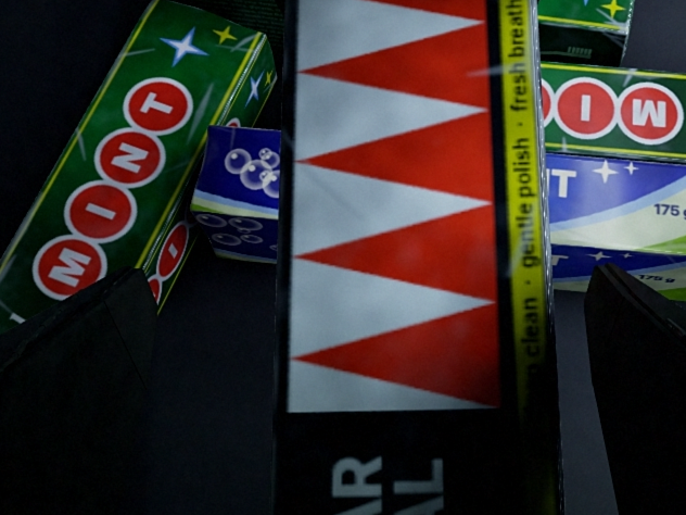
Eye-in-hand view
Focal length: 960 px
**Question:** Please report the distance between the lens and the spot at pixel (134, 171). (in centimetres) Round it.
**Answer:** 37 cm.

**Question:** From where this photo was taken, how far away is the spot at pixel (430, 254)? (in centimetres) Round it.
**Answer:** 16 cm.

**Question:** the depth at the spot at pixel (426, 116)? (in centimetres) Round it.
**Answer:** 16 cm.

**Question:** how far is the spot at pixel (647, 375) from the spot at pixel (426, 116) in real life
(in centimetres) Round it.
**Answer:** 7 cm.

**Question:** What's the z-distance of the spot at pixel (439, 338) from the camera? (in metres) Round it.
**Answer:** 0.15 m.

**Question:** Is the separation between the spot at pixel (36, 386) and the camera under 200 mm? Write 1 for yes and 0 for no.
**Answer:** 1

